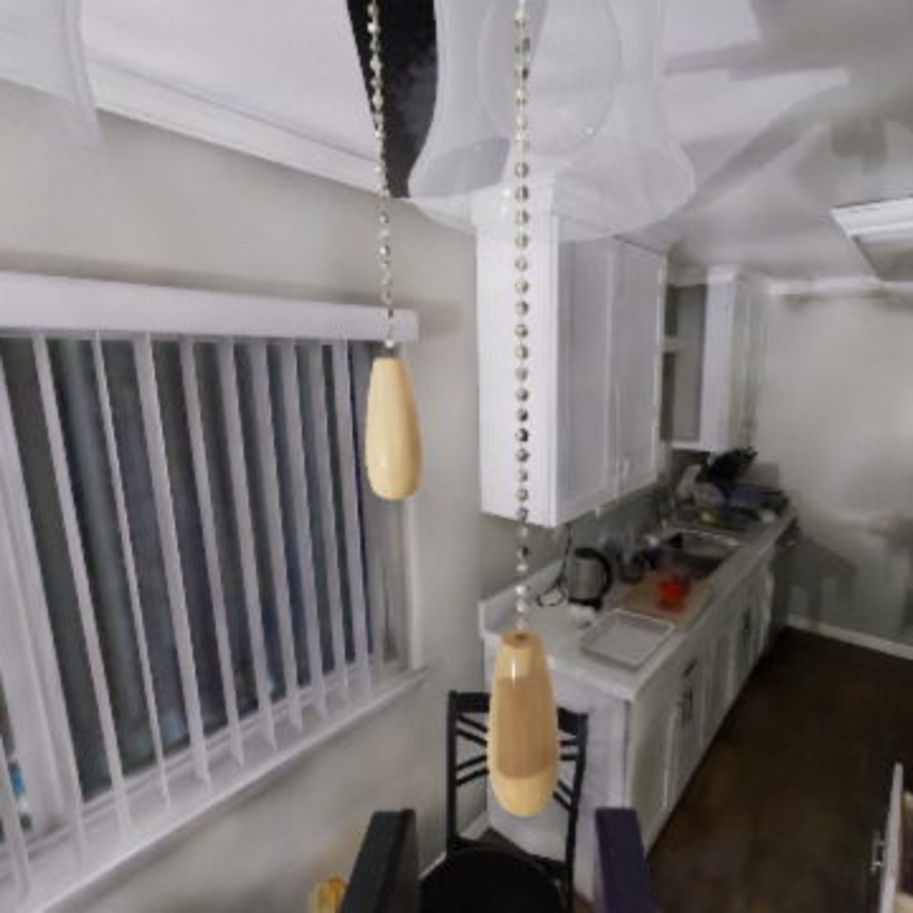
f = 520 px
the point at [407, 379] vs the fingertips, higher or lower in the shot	higher
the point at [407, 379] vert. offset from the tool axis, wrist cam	up: 0.08 metres
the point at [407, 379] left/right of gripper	left
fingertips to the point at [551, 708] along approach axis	0.03 metres
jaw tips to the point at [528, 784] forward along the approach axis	0.02 metres
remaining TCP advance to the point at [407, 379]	0.08 metres
